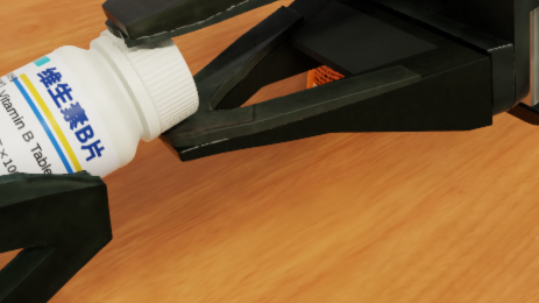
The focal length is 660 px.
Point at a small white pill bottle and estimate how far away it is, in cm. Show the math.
Pixel: (77, 91)
Edge pixels: (7, 74), (55, 173)
Size in pixels = sqrt((55 - 7)^2 + (173 - 74)^2) = 110 px
Actual size: about 2.2 cm
Depth = focal length * actual size / size in pixels = 660 * 2.2 / 110 = 13.2 cm
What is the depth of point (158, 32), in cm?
12.5
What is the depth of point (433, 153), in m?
0.396
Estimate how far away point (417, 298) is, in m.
0.318
